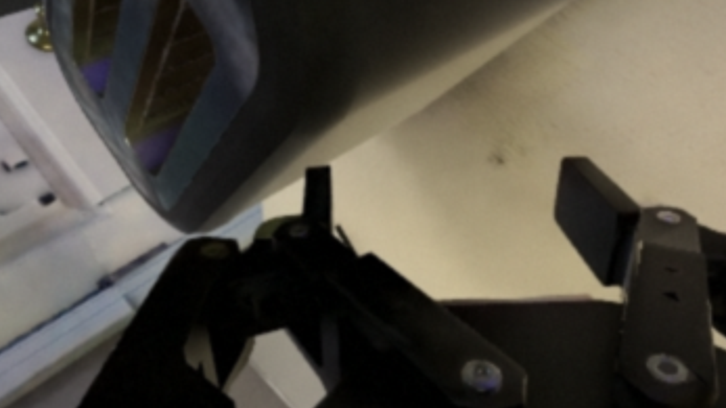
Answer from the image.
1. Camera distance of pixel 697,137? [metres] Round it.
roughly 0.27 metres
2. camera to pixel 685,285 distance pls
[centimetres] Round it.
roughly 9 centimetres
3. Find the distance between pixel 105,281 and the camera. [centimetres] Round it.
roughly 66 centimetres
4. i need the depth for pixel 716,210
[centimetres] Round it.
roughly 28 centimetres
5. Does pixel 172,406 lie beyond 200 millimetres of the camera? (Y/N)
N
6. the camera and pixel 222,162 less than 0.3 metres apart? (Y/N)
Y
